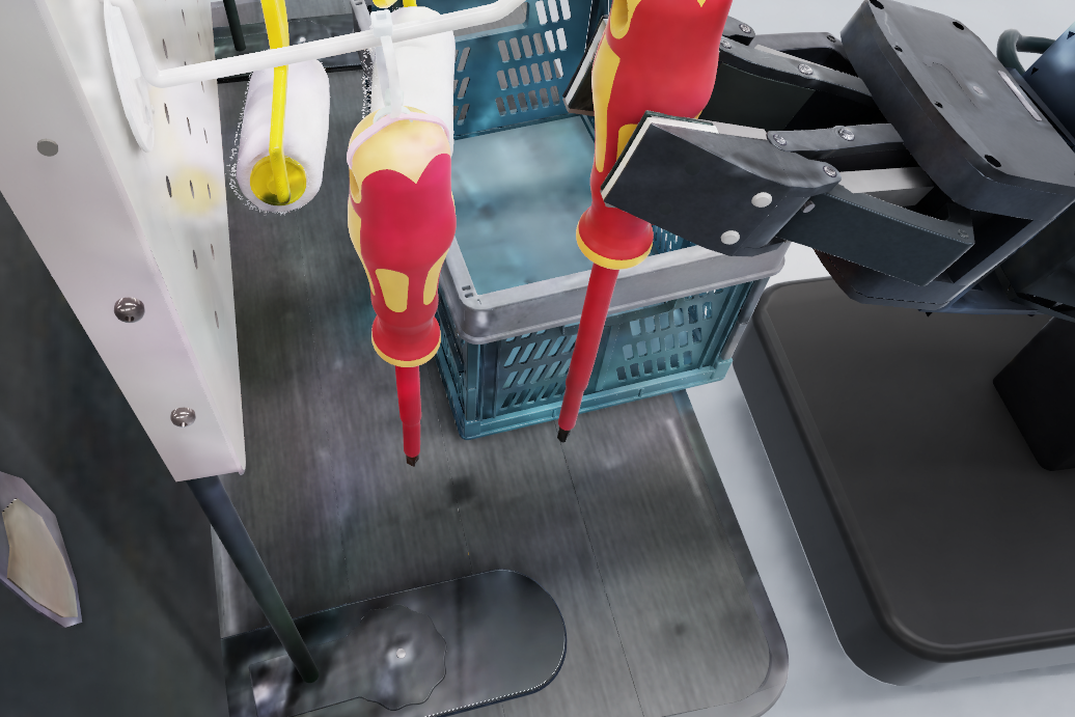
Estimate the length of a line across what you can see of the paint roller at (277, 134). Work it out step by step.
Actual size ≈ 4.1 cm
Endpoints: (241, 129), (326, 141)
Apparent size = √((326 - 241)² + (141 - 129)²) = 86 px
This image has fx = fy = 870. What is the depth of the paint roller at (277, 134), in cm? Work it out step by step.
Distance = focal length · actual size / apparent size = 870 · 4.1 / 86 = 41.5 cm
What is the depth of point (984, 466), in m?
1.138
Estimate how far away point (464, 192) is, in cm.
72.0
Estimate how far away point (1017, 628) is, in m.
1.028
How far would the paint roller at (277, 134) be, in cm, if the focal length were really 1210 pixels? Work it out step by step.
Distance = focal length · actual size / apparent size = 1210 · 4.1 / 86 = 57.7 cm
